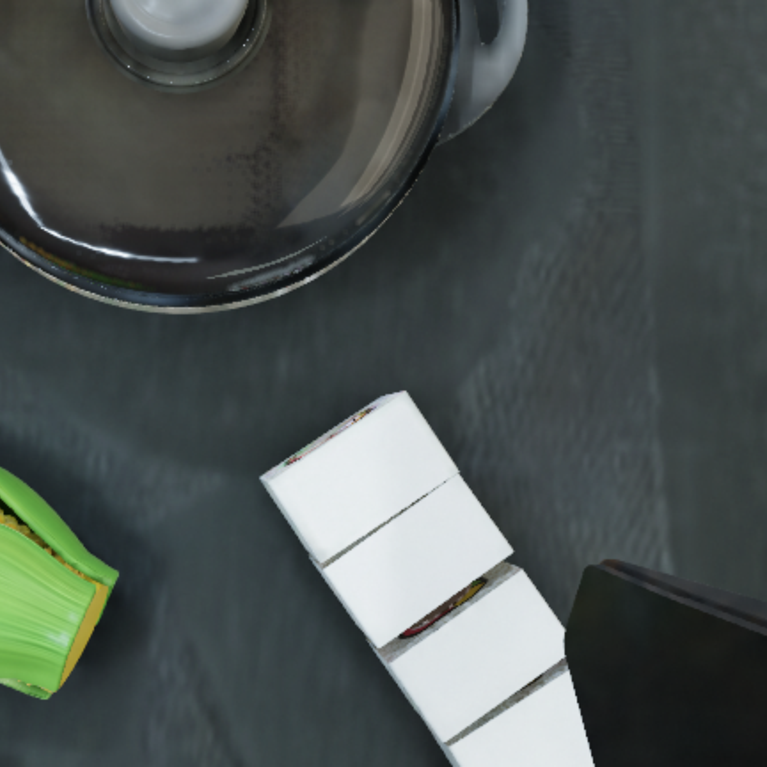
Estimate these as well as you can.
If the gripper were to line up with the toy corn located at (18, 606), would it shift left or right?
Left.

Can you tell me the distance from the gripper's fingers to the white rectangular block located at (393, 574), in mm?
About 165 mm.

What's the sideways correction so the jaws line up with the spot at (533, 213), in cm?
8.2 cm right.

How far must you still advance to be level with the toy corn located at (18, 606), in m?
About 0.096 m.

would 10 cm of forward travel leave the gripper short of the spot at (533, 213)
Yes.

